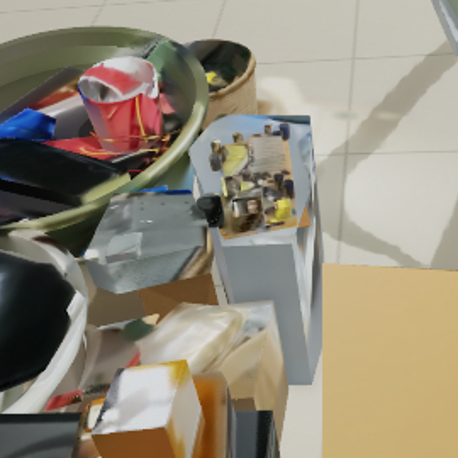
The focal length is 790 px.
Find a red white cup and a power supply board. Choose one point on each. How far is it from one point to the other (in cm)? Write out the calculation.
Red white cup: at (117, 109), depth ≈ 94.8 cm
Power supply board: at (267, 168), depth ≈ 89.1 cm
Offset in the image plane ≈ 19.3 cm
Depth offset = 94.8 - 89.1 = 5.7 cm
Straight-line distance = sqrt(offset in the image plane^2 + depth offset^2) = sqrt(19.3^2 + 5.7^2) = 20.1 cm
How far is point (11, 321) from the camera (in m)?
0.684
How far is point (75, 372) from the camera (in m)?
0.756
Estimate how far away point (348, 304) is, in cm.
51.5
